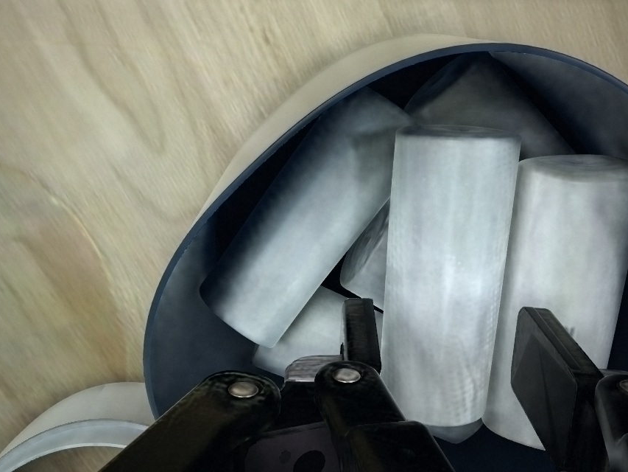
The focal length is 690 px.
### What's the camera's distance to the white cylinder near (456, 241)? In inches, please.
About 6.9 in

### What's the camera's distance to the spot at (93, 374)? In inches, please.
About 10.3 in

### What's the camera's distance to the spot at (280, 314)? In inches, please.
About 7.9 in

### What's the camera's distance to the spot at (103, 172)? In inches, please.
About 9.4 in

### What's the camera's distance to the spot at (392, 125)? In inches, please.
About 7.8 in

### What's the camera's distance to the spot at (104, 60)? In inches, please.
About 8.9 in

